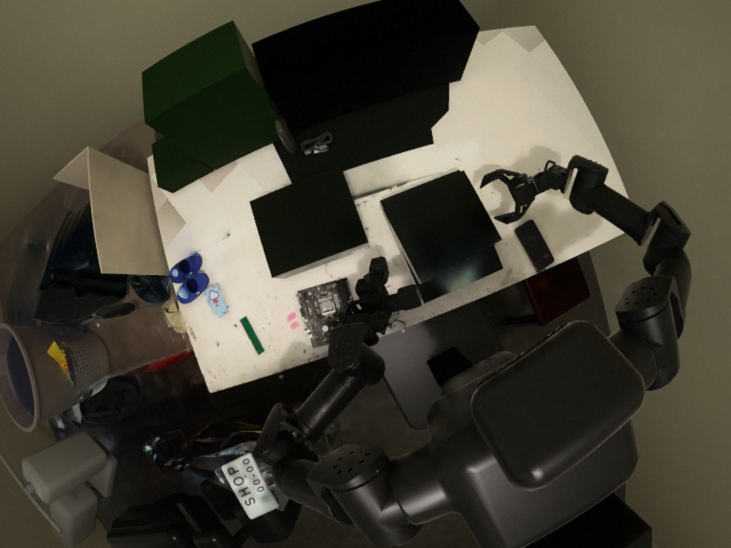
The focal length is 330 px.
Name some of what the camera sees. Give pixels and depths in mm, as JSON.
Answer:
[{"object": "black box", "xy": [316, 218], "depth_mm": 904}, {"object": "blue clog", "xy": [188, 266], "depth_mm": 1047}]

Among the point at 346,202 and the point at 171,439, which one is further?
the point at 171,439

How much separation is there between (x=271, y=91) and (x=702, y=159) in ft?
4.92

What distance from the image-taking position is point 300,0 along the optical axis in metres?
1.12

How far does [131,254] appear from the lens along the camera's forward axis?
896 mm

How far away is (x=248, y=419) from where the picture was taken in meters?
1.29

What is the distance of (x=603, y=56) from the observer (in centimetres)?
95.0

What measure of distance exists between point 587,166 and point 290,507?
177.9 cm

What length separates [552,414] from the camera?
216mm

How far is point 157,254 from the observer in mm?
1047

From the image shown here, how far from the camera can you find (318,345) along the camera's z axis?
1.02 metres

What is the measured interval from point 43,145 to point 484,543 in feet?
7.65

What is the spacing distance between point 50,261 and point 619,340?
4.904ft

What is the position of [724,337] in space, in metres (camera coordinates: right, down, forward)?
(1.502, 0.265, 0.756)

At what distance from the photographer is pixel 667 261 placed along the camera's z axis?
0.43 metres

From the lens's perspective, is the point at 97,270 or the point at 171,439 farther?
the point at 171,439

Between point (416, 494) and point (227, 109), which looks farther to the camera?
point (227, 109)

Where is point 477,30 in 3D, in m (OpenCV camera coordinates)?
(0.326, -0.709, 0.736)
